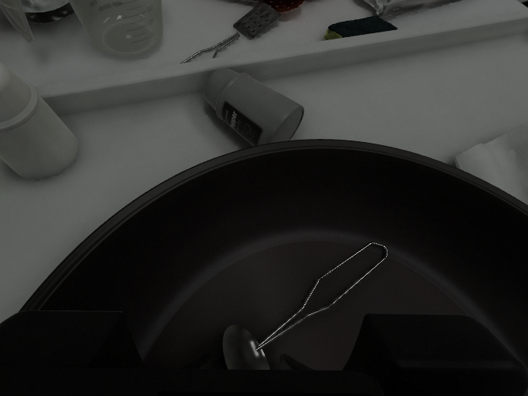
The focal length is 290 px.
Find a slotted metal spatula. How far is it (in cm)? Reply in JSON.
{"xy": [262, 7], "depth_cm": 30.3}
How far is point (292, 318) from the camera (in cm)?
16.8
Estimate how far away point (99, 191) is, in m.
0.20
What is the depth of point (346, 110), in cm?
25.7
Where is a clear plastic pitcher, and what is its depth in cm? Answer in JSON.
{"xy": [108, 3], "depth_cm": 20.9}
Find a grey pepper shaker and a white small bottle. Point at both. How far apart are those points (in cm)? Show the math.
Grey pepper shaker: at (245, 113), depth ~ 20.0 cm
White small bottle: at (35, 152), depth ~ 17.8 cm
Gap across the image ~ 13.1 cm
Depth gap = 20.0 - 17.8 = 2.2 cm
Total distance = sqrt(gap across the image**2 + depth gap**2) = sqrt(13.1**2 + 2.2**2) = 13.3 cm
